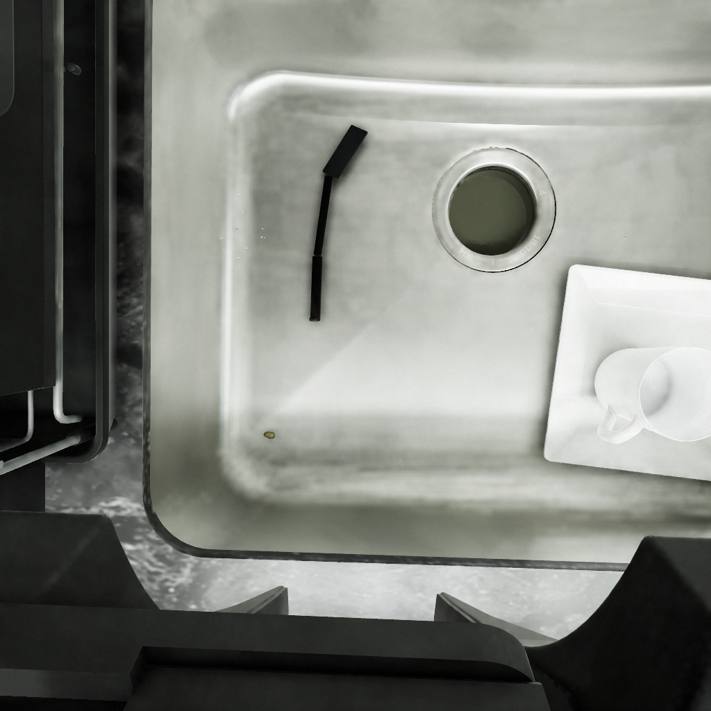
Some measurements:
(1) If I want the fingers aimed exactly at the black utensil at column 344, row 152, how do I shift them without going forward?
Solution: left 0.9 inches, up 5.2 inches
(2) What's the horizontal offset of the white cup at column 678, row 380 from the tool tip in this view?
Solution: right 10.8 inches
(3) Which of pixel column 139, row 442 and pixel column 558, row 545 is closer to the fingertips?
Solution: pixel column 139, row 442
